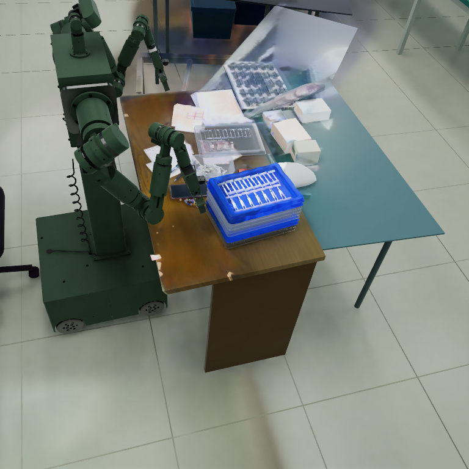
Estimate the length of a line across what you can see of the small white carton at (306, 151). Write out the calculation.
Physical size ~ 14.2 cm
Opposite edges: (290, 153), (320, 151)
Apparent size = sqrt((320 - 290)**2 + (153 - 151)**2) = 30 px
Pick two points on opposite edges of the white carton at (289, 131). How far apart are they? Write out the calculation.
Physical size ~ 14.5 cm
Opposite edges: (276, 141), (300, 124)
Apparent size = sqrt((300 - 276)**2 + (141 - 124)**2) = 29 px
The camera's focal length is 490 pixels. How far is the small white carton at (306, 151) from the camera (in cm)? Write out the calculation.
Distance from the camera = focal length * physical size / apparent size = 490 * 14.2 / 30 = 231.9 cm
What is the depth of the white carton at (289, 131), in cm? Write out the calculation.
Distance from the camera = focal length * physical size / apparent size = 490 * 14.5 / 29 = 245.0 cm
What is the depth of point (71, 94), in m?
1.623
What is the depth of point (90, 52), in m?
1.733
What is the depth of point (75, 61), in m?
1.682
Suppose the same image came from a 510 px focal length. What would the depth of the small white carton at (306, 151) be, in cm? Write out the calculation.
Distance from the camera = focal length * physical size / apparent size = 510 * 14.2 / 30 = 241.4 cm
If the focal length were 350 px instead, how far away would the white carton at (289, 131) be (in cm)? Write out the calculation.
Distance from the camera = focal length * physical size / apparent size = 350 * 14.5 / 29 = 175.0 cm
